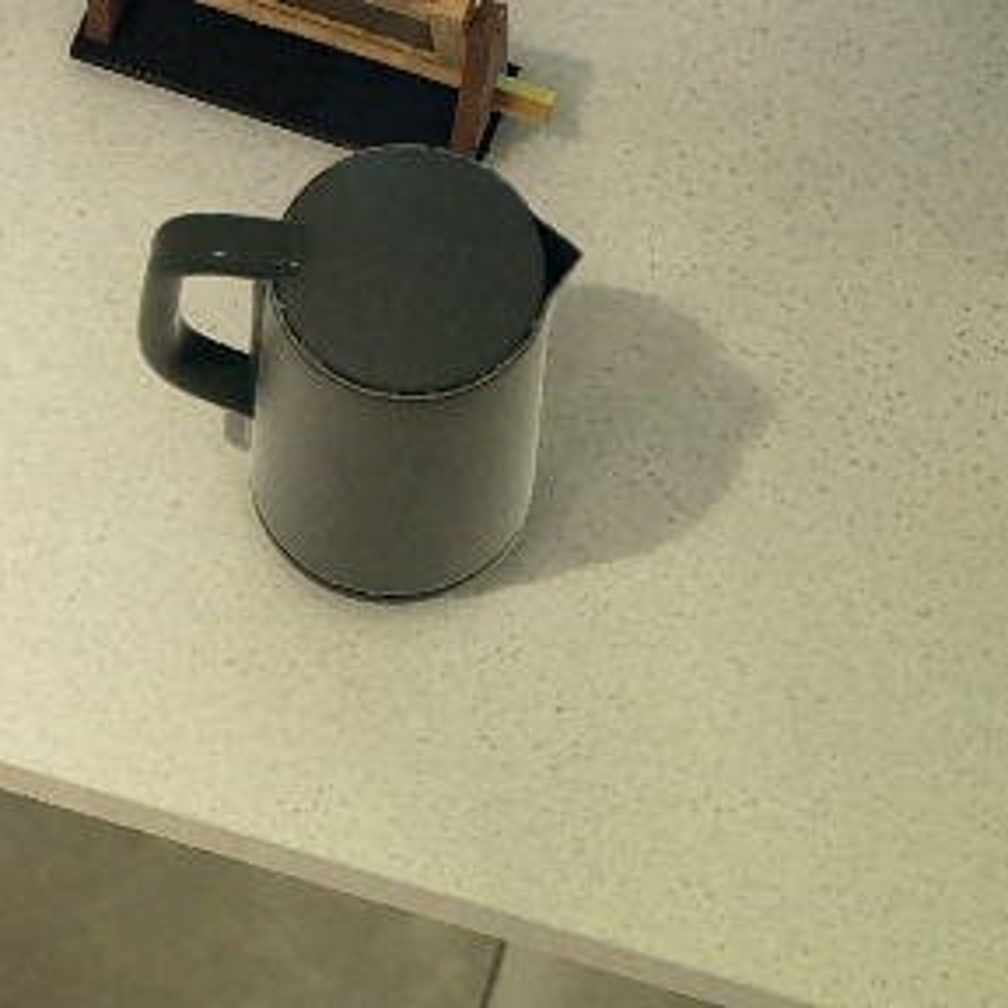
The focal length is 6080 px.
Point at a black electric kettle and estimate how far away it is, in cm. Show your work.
Pixel: (428, 439)
Edges: (136, 311), (541, 400)
Size in pixels = √((541 − 136)² + (400 − 311)²) = 415 px
Real size ≈ 19.1 cm
Distance from the camera = focal length × real size / size in pixels = 6080 × 19.1 / 415 = 279.8 cm
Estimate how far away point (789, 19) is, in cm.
306.5
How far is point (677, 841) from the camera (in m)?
2.889
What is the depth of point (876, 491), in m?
2.962
